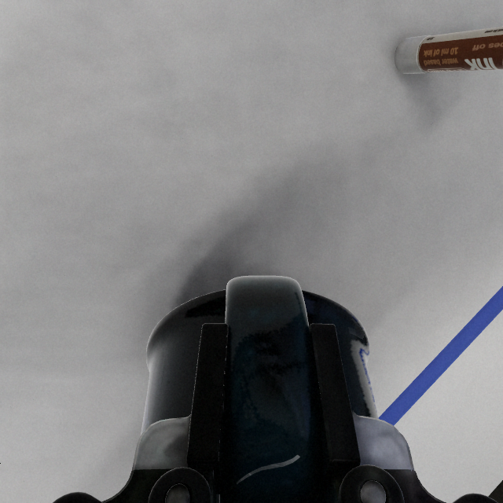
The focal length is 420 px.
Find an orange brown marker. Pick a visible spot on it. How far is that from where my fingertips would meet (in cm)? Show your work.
Where the fingertips would meet: at (267, 343), depth ~ 12.2 cm
Orange brown marker: at (450, 54), depth ~ 19.5 cm
Forward = object depth - fingertip depth = 19.5 - 12.2 = 7.3 cm
Right of the fingertips ~ 8.8 cm
Down from the fingertips ~ -11.9 cm
Distance = sqrt(forward**2 + right**2 + down**2) = sqrt(7.3**2 + 8.8**2 + (-11.9)**2) = 16.5 cm
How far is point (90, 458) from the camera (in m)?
0.23
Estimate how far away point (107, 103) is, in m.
0.17
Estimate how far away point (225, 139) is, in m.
0.20
